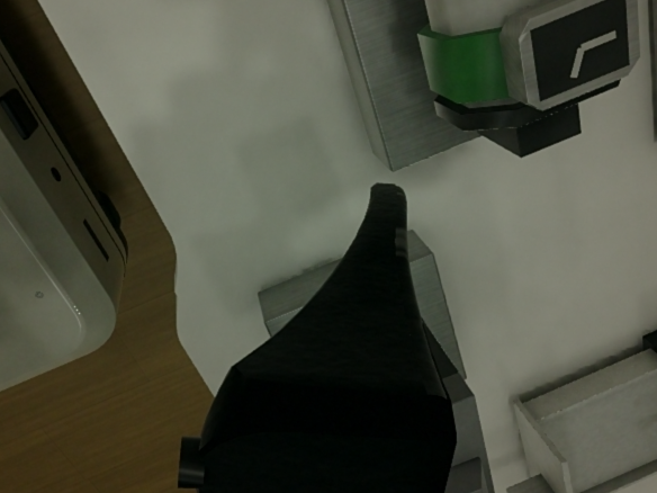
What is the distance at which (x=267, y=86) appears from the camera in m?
0.228

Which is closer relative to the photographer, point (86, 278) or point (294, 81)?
point (294, 81)

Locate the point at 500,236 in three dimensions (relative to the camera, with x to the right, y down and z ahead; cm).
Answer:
(8.9, -0.5, 29.4)

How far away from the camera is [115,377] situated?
1.150 m

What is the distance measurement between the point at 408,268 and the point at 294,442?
0.041 m

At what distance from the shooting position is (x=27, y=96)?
0.636 metres

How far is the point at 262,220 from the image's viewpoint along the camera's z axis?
256 mm

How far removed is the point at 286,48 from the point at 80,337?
520 millimetres

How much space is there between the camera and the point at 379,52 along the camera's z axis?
20.6 cm

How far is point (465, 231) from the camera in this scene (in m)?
0.287

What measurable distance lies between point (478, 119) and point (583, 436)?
0.900 ft

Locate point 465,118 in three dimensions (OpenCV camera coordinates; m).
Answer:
(0.042, -0.040, 0.172)

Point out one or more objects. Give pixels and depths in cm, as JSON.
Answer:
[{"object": "watch", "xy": [572, 25], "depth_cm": 14.5}, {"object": "black box", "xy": [656, 390], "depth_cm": 36.0}]

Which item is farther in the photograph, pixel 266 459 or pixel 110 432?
pixel 110 432

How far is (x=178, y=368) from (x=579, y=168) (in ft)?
3.420

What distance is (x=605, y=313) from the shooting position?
0.339m

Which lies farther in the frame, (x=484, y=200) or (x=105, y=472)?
(x=105, y=472)

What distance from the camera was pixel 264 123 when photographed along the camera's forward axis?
235 millimetres
